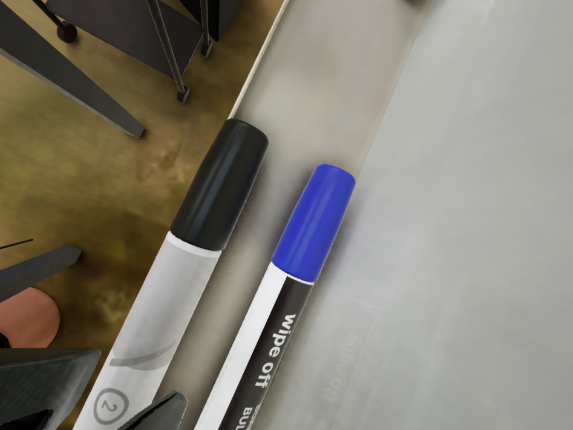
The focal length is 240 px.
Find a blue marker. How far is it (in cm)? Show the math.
Position in the image: (222, 418)
Endpoints: (219, 374), (264, 395)
Span in pixels = √((264 - 219)² + (395 - 374)²) = 50 px
Real span ≈ 1.6 cm
Depth = focal length · real span / span in pixels = 240 · 1.6 / 50 = 7.7 cm
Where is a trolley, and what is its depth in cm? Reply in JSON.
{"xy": [109, 17], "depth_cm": 63.4}
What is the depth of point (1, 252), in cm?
68.9
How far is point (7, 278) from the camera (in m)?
0.49
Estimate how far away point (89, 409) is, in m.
0.07
